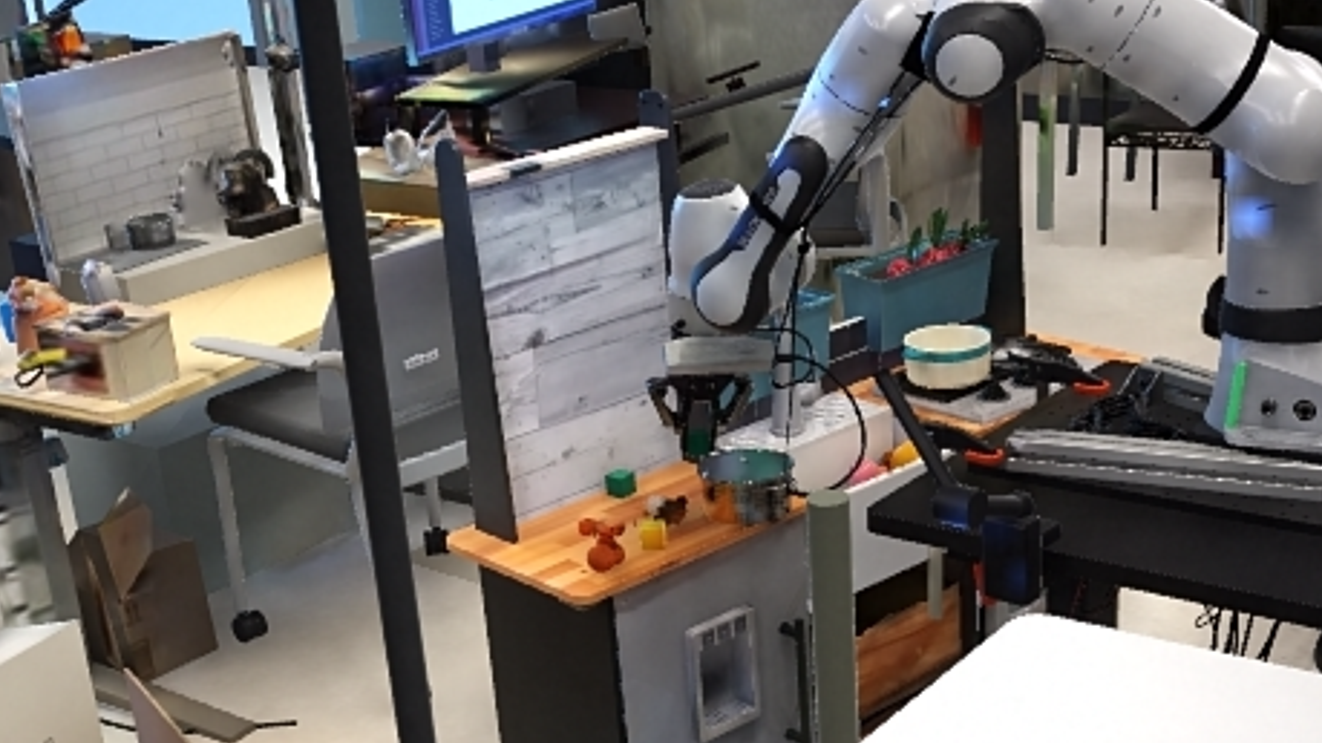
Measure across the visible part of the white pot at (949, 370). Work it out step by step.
Physical span ≈ 12.6 cm
Edges: (905, 357), (990, 357)
Span in pixels = 990 − 905 = 85 px
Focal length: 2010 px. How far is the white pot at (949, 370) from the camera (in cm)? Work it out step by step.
Distance from the camera = focal length × physical span / span in pixels = 2010 × 12.6 / 85 = 298.0 cm
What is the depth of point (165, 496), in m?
3.889
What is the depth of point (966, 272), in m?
3.082
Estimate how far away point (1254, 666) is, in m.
1.798
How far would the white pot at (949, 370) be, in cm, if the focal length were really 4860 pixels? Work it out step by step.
Distance from the camera = focal length × physical span / span in pixels = 4860 × 12.6 / 85 = 720.4 cm
